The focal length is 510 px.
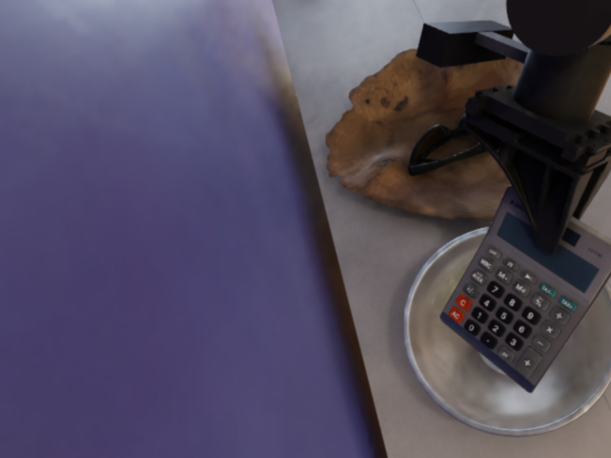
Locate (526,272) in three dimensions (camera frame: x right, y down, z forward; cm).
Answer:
(17.9, 3.5, 39.8)

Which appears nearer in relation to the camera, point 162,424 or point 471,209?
point 162,424

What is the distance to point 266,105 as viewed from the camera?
74.7cm

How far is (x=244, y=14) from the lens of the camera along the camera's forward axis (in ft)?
2.844

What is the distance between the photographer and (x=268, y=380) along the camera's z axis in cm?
40.2

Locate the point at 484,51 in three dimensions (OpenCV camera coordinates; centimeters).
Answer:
(14.3, -14.2, 39.1)

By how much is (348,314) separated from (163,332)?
415 mm

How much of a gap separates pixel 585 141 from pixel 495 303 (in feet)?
0.528

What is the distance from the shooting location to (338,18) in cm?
82.8

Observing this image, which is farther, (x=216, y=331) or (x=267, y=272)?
(x=267, y=272)

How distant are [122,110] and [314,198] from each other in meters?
0.447

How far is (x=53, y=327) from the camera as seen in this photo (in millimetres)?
238

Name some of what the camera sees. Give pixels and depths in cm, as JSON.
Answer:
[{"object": "black sunglasses", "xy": [418, 153], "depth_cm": 61.8}, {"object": "grey calculator", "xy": [530, 308], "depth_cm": 39.6}]

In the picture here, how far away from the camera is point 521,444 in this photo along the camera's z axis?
0.480 meters

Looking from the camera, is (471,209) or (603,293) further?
(471,209)

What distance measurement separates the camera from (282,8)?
0.895 m

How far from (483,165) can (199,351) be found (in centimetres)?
42.0

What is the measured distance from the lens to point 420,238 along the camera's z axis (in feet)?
2.004
